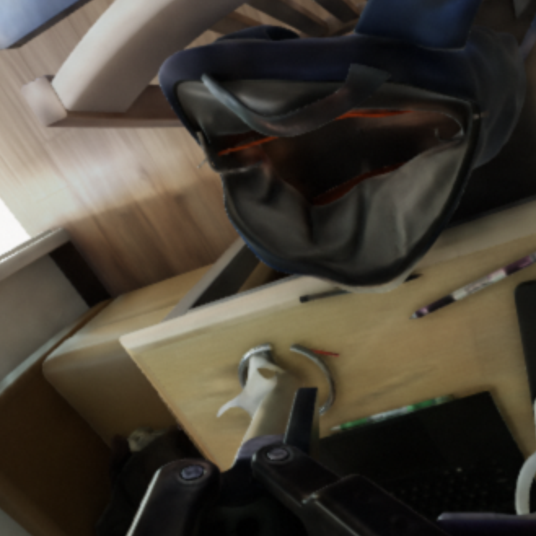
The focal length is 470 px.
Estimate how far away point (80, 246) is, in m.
1.53
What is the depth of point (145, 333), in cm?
65.2
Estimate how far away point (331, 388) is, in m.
0.62
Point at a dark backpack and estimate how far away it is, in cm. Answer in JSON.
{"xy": [357, 173], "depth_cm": 57.1}
